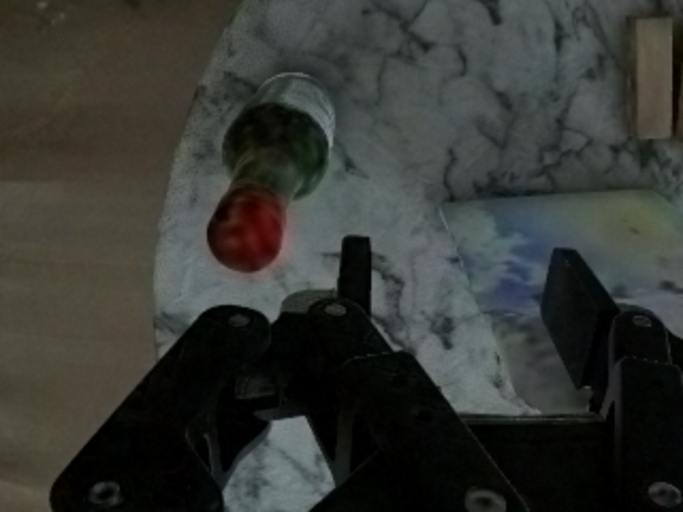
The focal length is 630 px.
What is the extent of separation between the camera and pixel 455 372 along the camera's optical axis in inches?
17.38

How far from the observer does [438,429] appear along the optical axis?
8.4 centimetres

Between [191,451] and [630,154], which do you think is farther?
[630,154]

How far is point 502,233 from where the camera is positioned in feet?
1.097

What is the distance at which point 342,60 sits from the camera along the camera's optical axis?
34.9 cm

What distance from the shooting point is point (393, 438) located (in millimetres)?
83

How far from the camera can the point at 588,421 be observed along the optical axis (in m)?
0.097

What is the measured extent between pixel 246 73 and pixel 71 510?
0.314 metres

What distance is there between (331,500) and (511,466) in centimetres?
2.7

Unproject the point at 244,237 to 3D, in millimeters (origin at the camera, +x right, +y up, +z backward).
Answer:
(-31, 6, -197)

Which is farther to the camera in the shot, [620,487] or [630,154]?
[630,154]

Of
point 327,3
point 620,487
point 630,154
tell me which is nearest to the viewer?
point 620,487

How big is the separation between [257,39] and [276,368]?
0.272 m

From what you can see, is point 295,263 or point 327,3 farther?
point 295,263

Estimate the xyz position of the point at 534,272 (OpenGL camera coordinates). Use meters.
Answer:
(0.093, -0.008, -0.291)

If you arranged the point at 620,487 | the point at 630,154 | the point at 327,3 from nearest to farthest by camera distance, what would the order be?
the point at 620,487, the point at 327,3, the point at 630,154

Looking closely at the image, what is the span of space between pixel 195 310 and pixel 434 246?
16.7 cm

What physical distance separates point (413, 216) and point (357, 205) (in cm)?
3.5

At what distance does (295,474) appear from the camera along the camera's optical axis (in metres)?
0.489

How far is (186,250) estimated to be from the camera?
1.321ft

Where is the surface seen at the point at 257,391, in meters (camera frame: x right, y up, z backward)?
(-0.016, -0.026, -0.117)

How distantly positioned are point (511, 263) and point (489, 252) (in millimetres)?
16

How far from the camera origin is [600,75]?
347 millimetres
